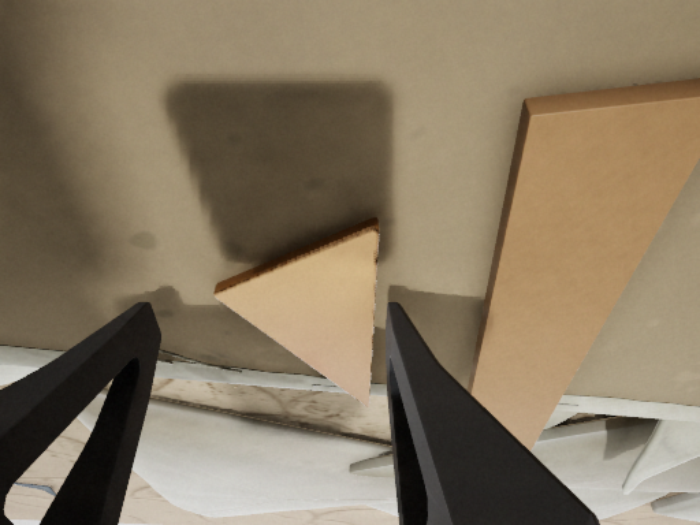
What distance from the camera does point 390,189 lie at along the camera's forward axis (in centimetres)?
11.5

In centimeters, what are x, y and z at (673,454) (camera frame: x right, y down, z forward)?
(21.6, 12.8, 33.0)

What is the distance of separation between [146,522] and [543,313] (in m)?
0.75

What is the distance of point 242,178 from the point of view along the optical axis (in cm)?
11.2

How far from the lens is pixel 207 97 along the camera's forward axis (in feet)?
0.32

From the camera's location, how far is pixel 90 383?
0.340 ft

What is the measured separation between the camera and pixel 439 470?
0.07 m

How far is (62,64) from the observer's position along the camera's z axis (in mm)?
90

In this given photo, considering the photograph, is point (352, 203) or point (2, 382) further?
point (2, 382)

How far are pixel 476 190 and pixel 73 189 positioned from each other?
9.4cm

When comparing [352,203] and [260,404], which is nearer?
[352,203]

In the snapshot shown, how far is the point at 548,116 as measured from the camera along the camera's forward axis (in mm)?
92

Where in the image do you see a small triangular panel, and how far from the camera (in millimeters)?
(313, 289), 139 millimeters

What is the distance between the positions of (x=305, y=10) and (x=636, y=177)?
0.07 meters

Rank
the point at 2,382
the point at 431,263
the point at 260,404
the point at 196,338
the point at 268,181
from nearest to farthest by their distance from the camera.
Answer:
the point at 268,181, the point at 431,263, the point at 196,338, the point at 2,382, the point at 260,404

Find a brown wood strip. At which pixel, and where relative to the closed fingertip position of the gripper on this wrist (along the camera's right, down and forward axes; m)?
(547, 313), offset (0.080, 0.000, 0.010)

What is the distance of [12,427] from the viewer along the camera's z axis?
8.1cm

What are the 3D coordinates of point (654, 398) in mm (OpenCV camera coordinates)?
(130, 58, 211)

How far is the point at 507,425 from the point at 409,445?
0.12 m
